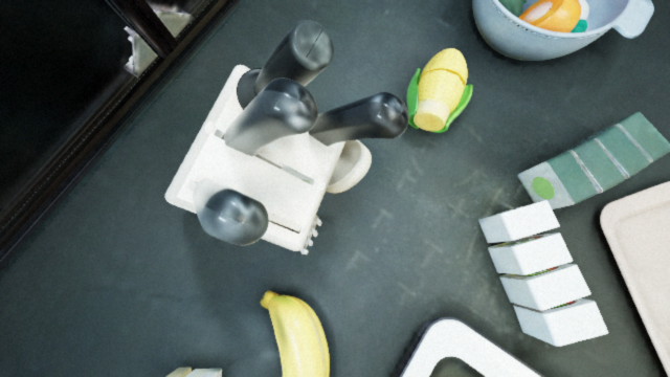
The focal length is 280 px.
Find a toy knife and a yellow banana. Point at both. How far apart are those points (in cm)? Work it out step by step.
Toy knife: at (335, 125), depth ≈ 11.6 cm
Yellow banana: at (307, 339), depth ≈ 19.3 cm
Offset in the image plane ≈ 13.2 cm
Depth offset = 19.3 - 11.6 = 7.7 cm
Total distance = √(offset in the image plane² + depth offset²) = √(13.2² + 7.7²) = 15.3 cm
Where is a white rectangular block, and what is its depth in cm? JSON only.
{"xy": [517, 262], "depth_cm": 19.5}
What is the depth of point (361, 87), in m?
0.271
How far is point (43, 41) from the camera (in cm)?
19.8
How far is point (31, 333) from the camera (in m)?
0.228
